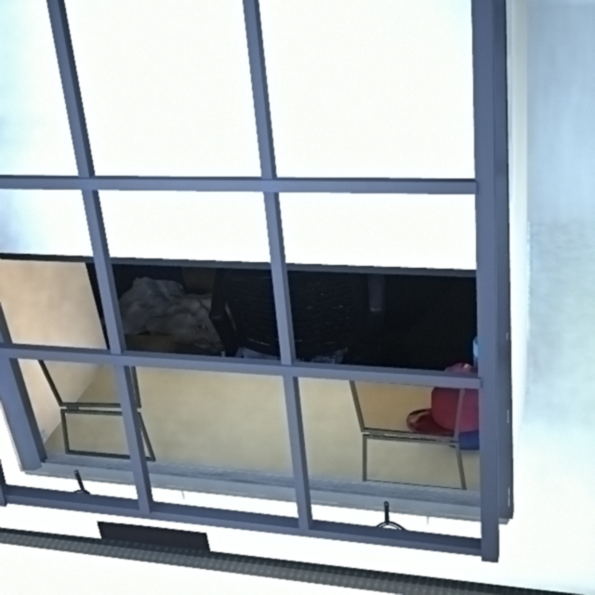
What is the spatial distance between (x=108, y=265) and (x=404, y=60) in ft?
2.42

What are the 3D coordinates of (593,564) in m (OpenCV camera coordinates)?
(0.873, 0.788, 3.041)

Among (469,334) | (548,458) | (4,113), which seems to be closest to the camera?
(4,113)

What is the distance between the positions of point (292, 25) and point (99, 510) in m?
1.22

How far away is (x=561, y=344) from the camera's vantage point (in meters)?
2.69

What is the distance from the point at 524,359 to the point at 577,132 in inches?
23.87

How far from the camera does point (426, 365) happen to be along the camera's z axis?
4.25m

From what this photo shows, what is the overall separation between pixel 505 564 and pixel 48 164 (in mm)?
1812

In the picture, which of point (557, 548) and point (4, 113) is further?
point (557, 548)

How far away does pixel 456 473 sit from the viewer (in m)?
2.49

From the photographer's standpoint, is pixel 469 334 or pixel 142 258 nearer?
pixel 142 258

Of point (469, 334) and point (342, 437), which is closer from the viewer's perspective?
point (342, 437)

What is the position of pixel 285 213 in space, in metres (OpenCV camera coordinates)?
(-0.025, -0.184, 2.253)

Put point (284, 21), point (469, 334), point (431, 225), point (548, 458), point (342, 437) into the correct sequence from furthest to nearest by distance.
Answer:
point (469, 334) → point (548, 458) → point (342, 437) → point (431, 225) → point (284, 21)

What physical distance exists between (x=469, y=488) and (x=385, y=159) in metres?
0.83

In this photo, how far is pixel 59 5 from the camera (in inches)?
75.90

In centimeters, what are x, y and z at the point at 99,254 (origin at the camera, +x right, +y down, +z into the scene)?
(-41.2, -9.0, 213.8)

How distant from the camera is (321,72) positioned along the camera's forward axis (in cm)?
206.2

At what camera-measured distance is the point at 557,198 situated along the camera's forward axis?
8.164 ft

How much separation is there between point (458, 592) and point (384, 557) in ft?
0.83

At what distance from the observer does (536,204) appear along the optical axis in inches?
98.79

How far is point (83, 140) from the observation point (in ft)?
6.68

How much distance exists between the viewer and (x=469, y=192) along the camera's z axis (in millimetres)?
1846
